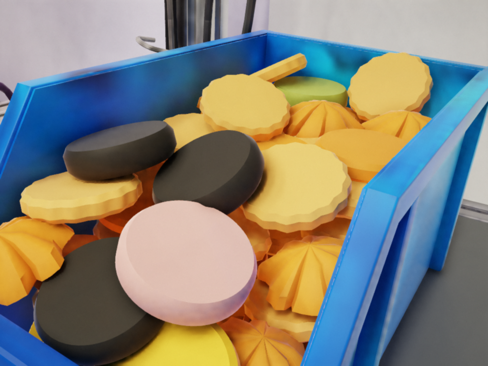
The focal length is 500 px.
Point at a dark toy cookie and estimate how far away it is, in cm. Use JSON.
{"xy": [135, 143], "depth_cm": 18.9}
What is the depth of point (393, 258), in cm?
15.4
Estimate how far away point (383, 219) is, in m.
0.125
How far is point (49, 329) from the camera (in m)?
0.154
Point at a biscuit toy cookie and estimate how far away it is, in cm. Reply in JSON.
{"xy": [41, 201], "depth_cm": 17.8}
